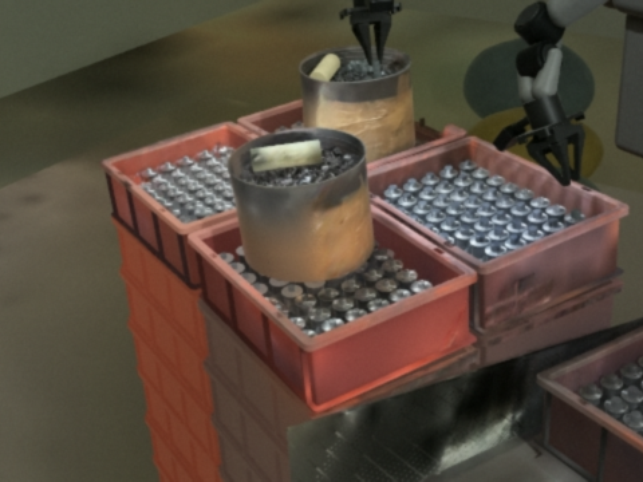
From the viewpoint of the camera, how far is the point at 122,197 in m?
1.893

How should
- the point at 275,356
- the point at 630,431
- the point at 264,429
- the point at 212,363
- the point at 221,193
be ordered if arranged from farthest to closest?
1. the point at 221,193
2. the point at 212,363
3. the point at 264,429
4. the point at 275,356
5. the point at 630,431

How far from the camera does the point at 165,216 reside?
1670mm

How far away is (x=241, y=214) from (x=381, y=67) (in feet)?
1.863

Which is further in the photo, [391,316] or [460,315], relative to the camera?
[460,315]

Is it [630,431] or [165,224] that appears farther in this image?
[165,224]

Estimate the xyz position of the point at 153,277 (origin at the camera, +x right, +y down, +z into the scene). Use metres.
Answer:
(-0.320, 0.070, 1.880)

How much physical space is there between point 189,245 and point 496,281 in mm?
512

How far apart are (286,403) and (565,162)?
0.575m

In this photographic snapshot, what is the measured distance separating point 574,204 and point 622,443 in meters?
0.435

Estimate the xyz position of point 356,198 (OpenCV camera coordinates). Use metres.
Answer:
(0.053, -0.063, 1.478)

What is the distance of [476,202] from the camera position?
1.702 metres

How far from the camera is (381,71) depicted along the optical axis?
190.7 cm

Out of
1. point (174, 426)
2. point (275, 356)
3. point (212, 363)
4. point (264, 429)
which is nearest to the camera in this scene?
point (275, 356)

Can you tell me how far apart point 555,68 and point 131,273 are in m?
0.924

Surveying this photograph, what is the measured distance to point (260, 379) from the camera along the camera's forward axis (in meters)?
1.540

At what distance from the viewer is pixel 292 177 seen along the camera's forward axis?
1.514 m

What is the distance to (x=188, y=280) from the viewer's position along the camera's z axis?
1690 mm

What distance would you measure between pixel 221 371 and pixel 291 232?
0.352 m

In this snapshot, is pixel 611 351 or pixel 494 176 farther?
pixel 494 176

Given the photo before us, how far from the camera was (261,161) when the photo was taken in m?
1.519

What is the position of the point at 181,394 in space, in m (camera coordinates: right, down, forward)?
(-0.270, 0.296, 1.906)

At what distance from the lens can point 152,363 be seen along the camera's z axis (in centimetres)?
204.7
